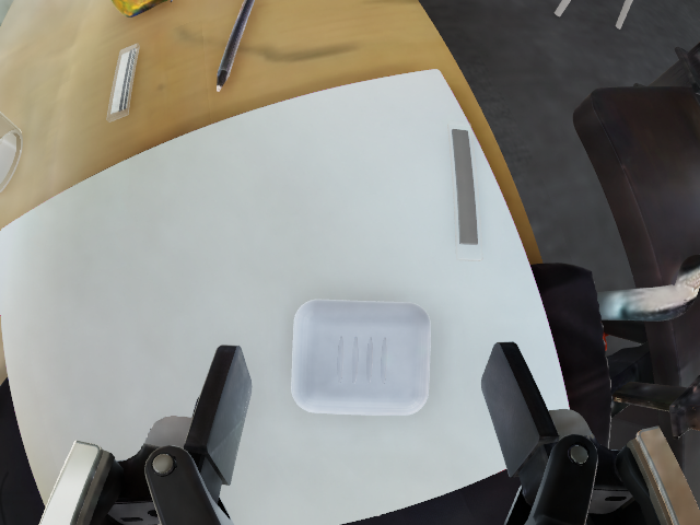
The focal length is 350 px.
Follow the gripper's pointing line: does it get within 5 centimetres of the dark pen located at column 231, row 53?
no

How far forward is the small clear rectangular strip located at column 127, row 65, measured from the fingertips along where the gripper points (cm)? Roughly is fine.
approximately 14 centimetres

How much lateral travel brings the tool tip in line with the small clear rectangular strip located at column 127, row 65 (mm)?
left: 160 millimetres

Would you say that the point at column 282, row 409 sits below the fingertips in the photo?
yes

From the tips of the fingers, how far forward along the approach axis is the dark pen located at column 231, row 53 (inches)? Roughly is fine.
approximately 5 inches

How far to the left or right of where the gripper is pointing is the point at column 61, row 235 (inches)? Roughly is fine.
left: 7 inches

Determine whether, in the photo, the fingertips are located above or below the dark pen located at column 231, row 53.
below

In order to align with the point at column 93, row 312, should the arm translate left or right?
left

